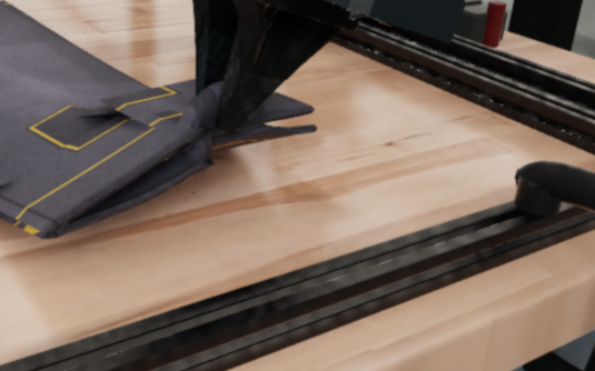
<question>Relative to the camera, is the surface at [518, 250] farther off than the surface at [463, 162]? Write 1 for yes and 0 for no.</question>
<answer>0</answer>
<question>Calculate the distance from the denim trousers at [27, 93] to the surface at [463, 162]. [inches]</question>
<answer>Around 11.0 inches</answer>
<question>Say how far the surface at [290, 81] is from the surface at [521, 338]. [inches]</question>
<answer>Around 11.7 inches</answer>
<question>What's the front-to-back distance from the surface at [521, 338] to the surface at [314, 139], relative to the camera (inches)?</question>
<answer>Around 5.4 inches</answer>
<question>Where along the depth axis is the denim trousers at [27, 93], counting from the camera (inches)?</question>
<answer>Around 19.3 inches</answer>
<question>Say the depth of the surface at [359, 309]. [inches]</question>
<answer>Around 12.5 inches</answer>
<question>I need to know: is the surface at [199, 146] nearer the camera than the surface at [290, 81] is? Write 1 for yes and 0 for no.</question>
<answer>1</answer>
